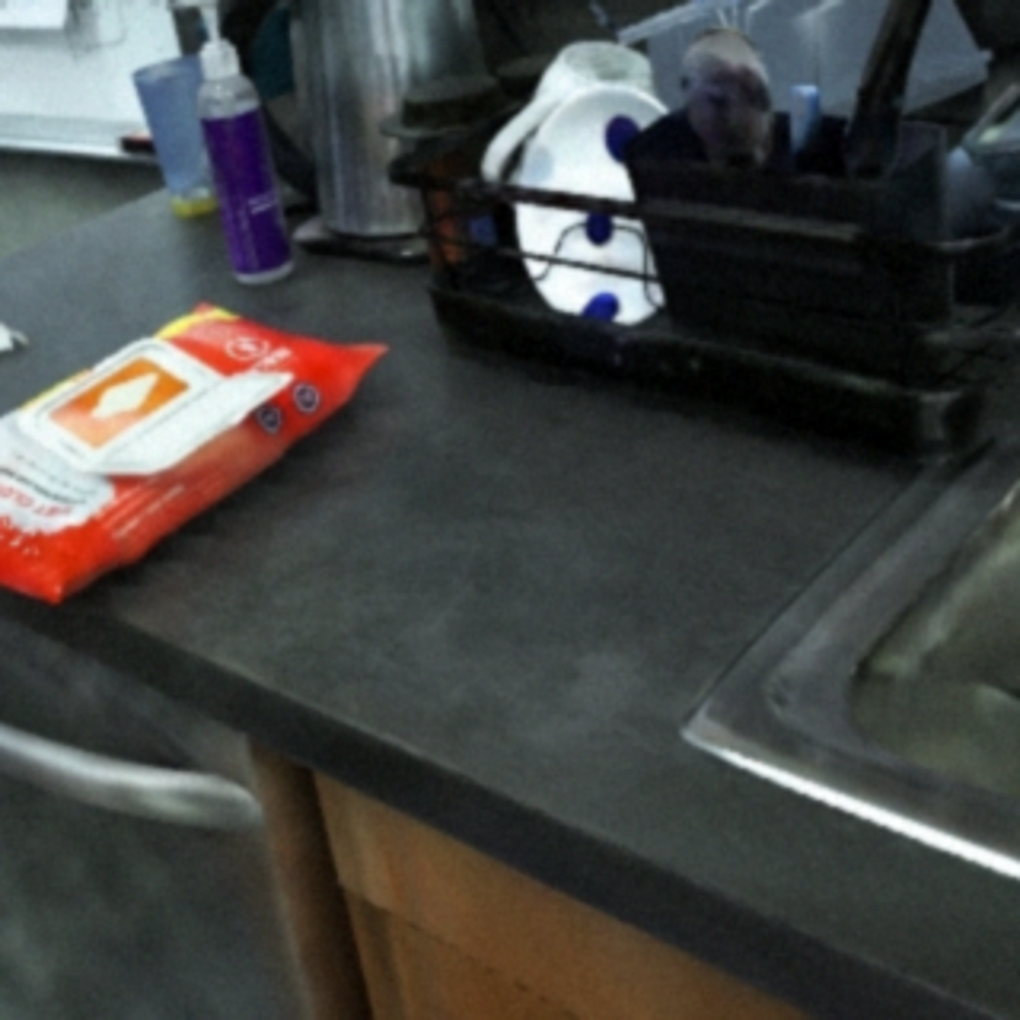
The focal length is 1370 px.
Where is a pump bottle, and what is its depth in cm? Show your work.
Location: (253, 208)
Edges: (206, 146), (267, 130)
Span in pixels = sqrt((267 - 206)^2 + (146 - 130)^2) = 63 px
Real span ≈ 4.7 cm
Depth = focal length * real span / span in pixels = 1370 * 4.7 / 63 = 102.2 cm
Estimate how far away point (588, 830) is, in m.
0.49
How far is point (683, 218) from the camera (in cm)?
67.3
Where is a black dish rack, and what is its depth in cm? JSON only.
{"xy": [932, 250], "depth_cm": 57.7}
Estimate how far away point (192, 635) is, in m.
0.65
